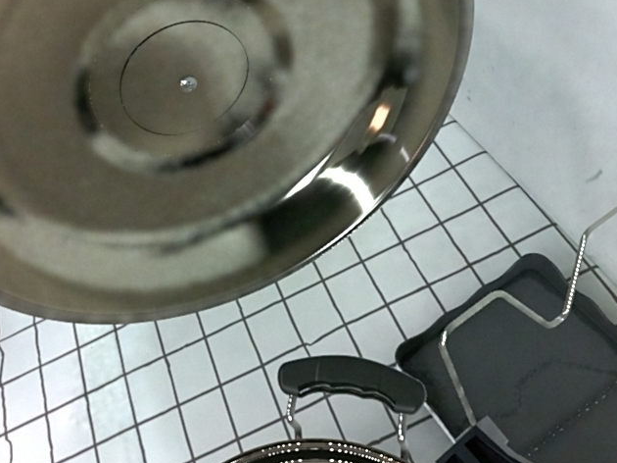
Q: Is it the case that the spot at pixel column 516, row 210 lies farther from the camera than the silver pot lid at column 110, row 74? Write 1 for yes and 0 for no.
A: 1
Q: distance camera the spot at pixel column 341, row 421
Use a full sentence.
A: As far as I can tell, the spot at pixel column 341, row 421 is 44.5 cm from the camera.
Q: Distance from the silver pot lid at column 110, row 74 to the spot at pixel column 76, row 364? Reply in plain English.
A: Straight-line distance, the spot at pixel column 76, row 364 to the silver pot lid at column 110, row 74: 38.0 cm.
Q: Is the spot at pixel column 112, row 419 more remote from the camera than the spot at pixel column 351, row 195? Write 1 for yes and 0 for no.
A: 1
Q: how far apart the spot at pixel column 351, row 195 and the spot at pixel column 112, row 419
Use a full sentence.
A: The spot at pixel column 112, row 419 lies at a distance from the spot at pixel column 351, row 195 of about 32.3 cm.
